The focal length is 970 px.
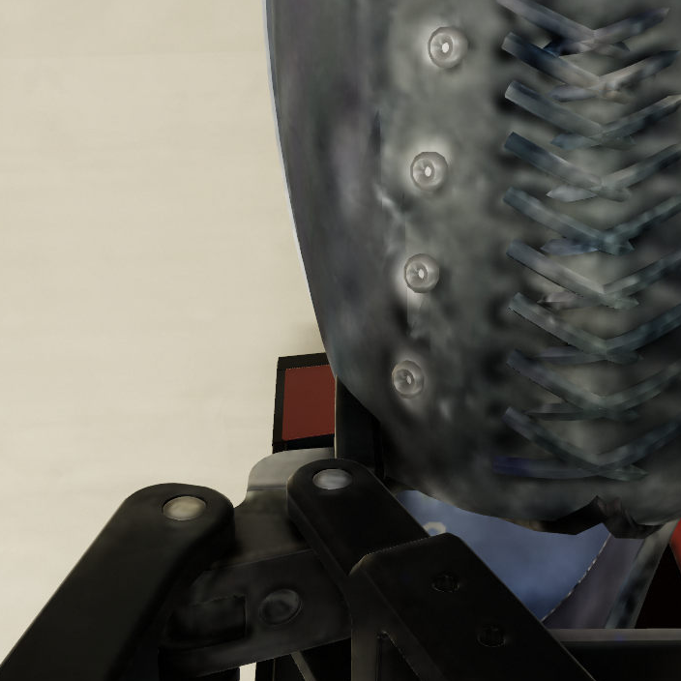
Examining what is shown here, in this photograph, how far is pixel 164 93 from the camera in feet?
1.21

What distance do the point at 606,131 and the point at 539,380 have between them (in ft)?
0.11

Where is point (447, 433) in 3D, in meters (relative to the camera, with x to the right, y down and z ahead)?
(0.015, 0.013, 0.131)

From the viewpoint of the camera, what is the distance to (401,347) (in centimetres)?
13.5

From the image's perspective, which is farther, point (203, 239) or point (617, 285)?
point (203, 239)

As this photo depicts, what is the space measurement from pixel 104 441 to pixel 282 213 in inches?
5.84

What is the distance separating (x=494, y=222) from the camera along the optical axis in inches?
4.93

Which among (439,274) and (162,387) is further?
(162,387)

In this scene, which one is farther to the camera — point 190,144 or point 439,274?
point 190,144

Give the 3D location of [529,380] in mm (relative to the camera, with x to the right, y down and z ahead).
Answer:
(24, 5, 124)

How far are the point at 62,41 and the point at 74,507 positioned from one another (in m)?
0.23

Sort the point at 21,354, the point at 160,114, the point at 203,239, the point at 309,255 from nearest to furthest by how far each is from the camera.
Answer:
1. the point at 309,255
2. the point at 160,114
3. the point at 203,239
4. the point at 21,354

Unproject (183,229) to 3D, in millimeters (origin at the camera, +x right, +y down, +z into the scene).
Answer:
(-65, -46, 403)

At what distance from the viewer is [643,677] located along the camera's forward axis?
9.5 cm

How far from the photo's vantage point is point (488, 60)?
0.410 ft

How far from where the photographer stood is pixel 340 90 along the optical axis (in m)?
0.14

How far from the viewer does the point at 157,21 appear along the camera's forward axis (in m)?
0.35

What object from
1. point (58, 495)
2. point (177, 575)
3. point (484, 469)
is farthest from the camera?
point (58, 495)

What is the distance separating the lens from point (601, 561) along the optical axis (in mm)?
218

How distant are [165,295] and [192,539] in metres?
0.32

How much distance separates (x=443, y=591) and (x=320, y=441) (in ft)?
0.88

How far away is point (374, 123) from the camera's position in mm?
133

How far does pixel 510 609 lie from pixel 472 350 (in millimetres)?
41
